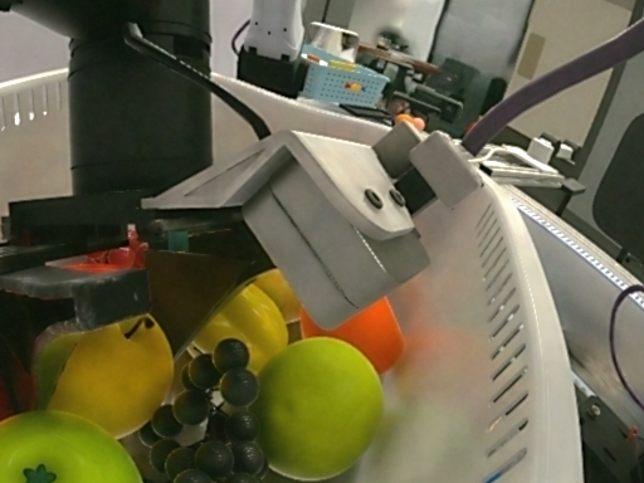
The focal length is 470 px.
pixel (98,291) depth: 10.4 cm.
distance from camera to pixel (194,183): 12.2 cm.
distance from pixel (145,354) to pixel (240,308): 7.2 cm.
